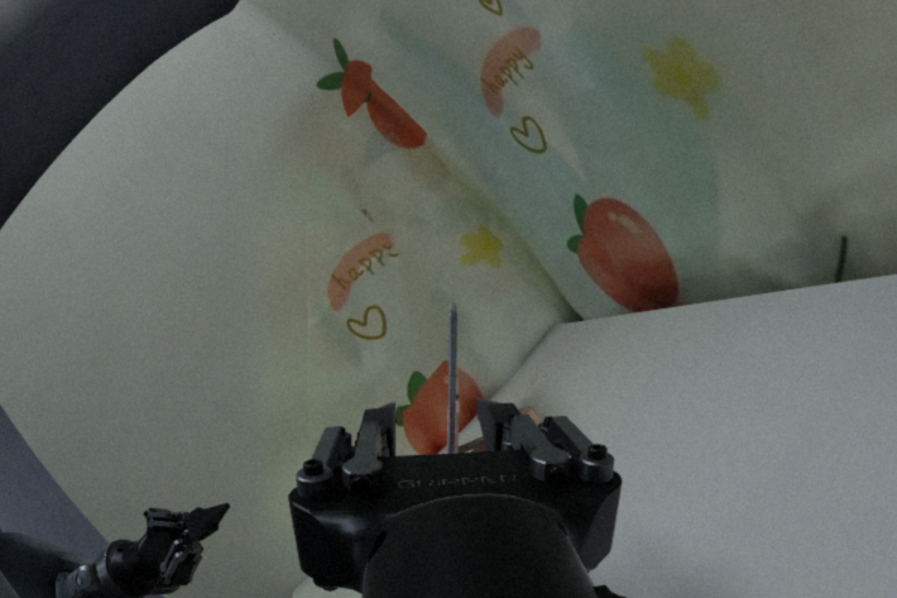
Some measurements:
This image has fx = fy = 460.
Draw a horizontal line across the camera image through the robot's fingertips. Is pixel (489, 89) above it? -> Yes.
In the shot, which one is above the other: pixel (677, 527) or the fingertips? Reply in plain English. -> In the shot, the fingertips are above pixel (677, 527).
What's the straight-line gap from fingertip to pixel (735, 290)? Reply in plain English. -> The separation between the fingertips and pixel (735, 290) measures 36.4 centimetres.
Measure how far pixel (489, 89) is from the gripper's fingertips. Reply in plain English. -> The straight-line distance between the gripper tips and pixel (489, 89) is 42.9 centimetres.
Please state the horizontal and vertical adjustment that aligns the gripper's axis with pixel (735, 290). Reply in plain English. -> Aligning the claw with pixel (735, 290) in the gripper frame takes 31.9 centimetres right and 5.8 centimetres up.
